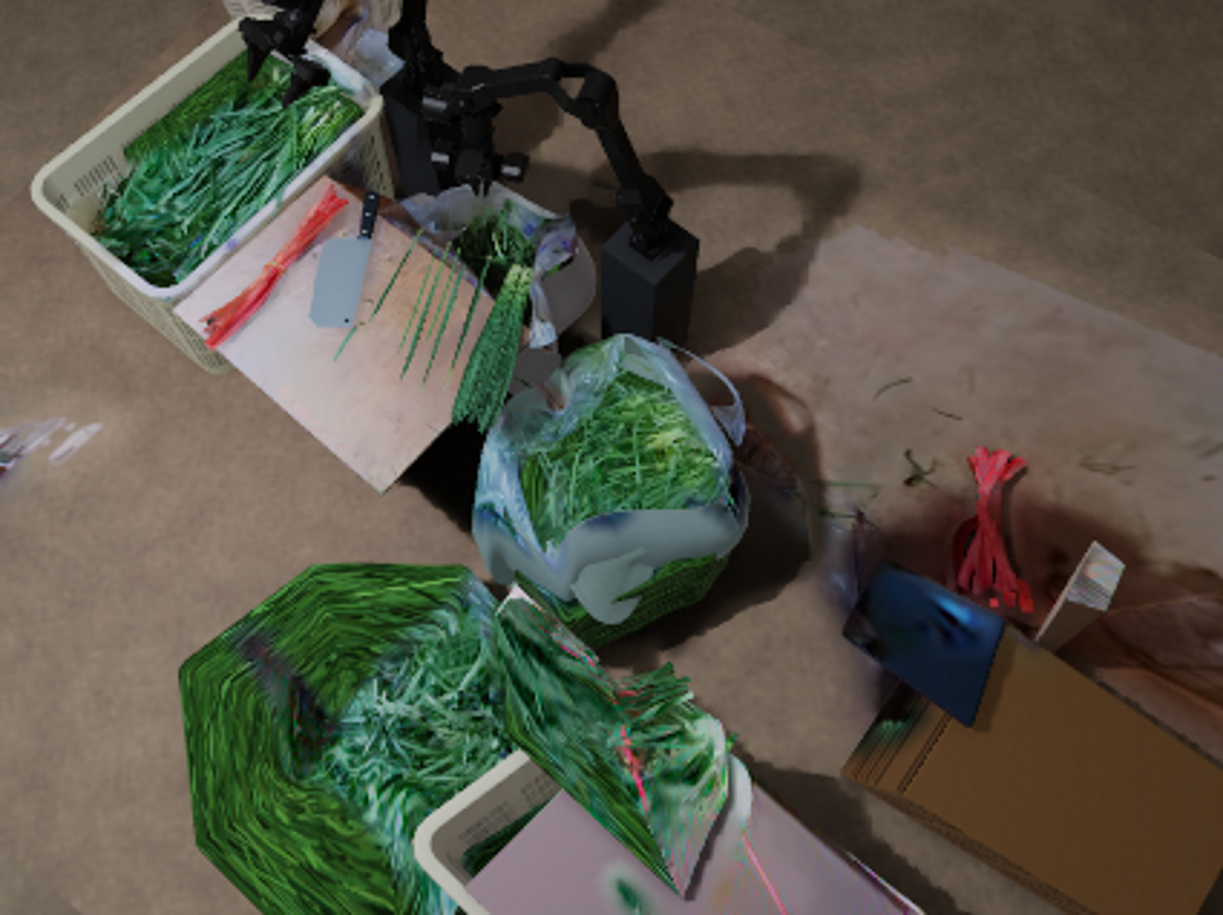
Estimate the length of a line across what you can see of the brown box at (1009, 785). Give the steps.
True span ≈ 40.9 cm
Edges: (967, 854), (1079, 672)
Span in the image = √((1079 - 967)² + (854 - 672)²) = 214 px
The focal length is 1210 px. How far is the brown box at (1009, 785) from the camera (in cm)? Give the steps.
Distance = focal length · true span / span in the image = 1210 · 40.9 / 214 = 231.3 cm
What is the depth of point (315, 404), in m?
2.29
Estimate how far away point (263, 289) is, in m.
2.36
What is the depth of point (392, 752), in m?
2.29
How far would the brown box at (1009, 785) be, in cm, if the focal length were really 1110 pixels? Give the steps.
Distance = focal length · true span / span in the image = 1110 · 40.9 / 214 = 212.1 cm
